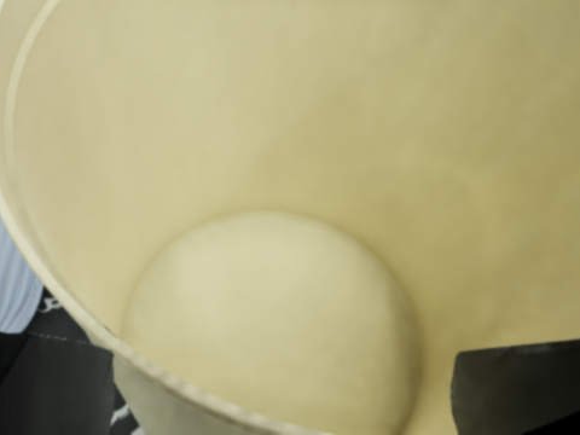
pixel x=375, y=103 lateral displacement from the jaws:
right: 69 millimeters
closer to fingertips, pixel x=251, y=208 vs pixel x=210, y=121:
pixel x=210, y=121
pixel x=375, y=103 observed depth:
360 millimeters
